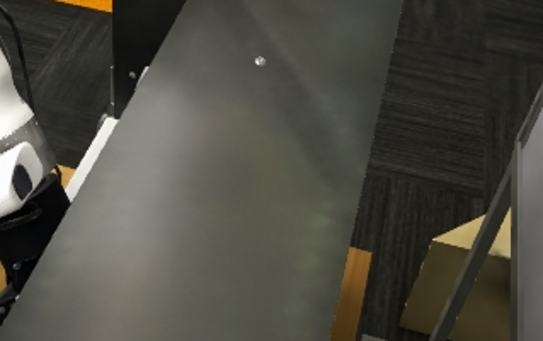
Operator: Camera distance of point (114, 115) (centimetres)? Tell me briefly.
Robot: Its depth is about 97.7 centimetres.
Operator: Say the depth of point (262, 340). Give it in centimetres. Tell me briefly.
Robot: Roughly 36.7 centimetres.
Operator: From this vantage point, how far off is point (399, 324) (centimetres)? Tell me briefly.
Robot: Somewhere near 178.5 centimetres.
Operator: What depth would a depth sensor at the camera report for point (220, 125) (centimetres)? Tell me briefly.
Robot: Close to 45.8 centimetres.
